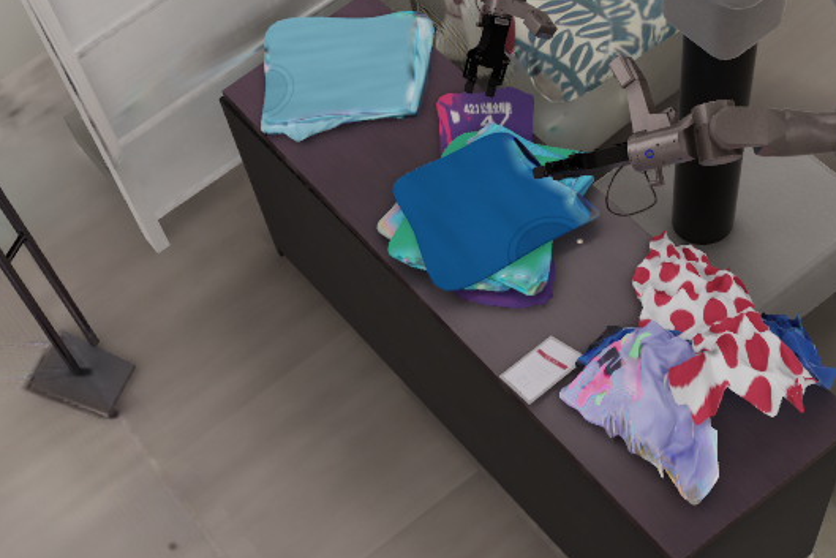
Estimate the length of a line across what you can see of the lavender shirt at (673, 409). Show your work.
True size ≈ 27.0 cm
Endpoints: (599, 350), (717, 445)
Apparent size = √((717 - 599)² + (445 - 350)²) = 151 px
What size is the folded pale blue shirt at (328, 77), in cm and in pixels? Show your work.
True size ≈ 35.1 cm
Endpoints: (265, 81), (431, 72)
Apparent size = √((431 - 265)² + (81 - 72)²) = 166 px
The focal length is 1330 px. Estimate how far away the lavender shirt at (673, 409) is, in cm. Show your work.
Depth = focal length × true size / apparent size = 1330 × 27.0 / 151 = 237.8 cm
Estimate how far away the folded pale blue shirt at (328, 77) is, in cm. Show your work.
Depth = focal length × true size / apparent size = 1330 × 35.1 / 166 = 281.2 cm
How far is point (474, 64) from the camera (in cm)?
255.8
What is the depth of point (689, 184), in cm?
267.9
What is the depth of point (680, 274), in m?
2.395
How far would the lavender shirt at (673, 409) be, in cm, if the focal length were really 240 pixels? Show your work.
Depth = focal length × true size / apparent size = 240 × 27.0 / 151 = 42.9 cm
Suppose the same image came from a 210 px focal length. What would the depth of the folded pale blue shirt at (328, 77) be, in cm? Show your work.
Depth = focal length × true size / apparent size = 210 × 35.1 / 166 = 44.4 cm
